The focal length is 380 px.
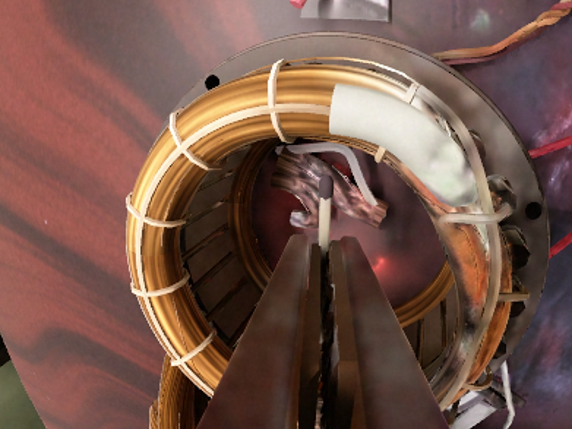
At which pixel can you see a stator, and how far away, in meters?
(457, 161), 0.057 meters

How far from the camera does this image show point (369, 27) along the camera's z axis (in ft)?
0.366

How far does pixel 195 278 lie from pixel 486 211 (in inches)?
3.37

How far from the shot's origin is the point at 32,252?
0.216 metres

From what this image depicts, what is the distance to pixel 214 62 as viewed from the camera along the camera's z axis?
133mm

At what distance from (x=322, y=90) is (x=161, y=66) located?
101 millimetres

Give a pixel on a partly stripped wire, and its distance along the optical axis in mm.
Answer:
[511, 44], 96 mm

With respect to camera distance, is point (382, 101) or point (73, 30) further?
point (73, 30)

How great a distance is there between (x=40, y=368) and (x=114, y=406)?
0.321ft

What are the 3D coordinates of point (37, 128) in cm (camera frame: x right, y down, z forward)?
(-13.8, -4.7, 17.8)

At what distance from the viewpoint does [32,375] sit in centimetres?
29.3

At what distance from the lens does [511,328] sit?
0.085 m

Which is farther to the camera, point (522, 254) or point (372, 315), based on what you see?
point (522, 254)

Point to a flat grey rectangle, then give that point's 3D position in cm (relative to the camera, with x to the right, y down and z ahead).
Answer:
(369, 8), at (2.6, -6.5, 10.7)

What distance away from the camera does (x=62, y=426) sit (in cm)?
31.6

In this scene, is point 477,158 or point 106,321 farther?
point 106,321

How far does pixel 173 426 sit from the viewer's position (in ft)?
0.446

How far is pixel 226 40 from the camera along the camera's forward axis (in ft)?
0.422

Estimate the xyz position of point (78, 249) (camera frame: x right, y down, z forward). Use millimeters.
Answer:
(-118, 20, 195)

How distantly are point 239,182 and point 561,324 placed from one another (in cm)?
13.6
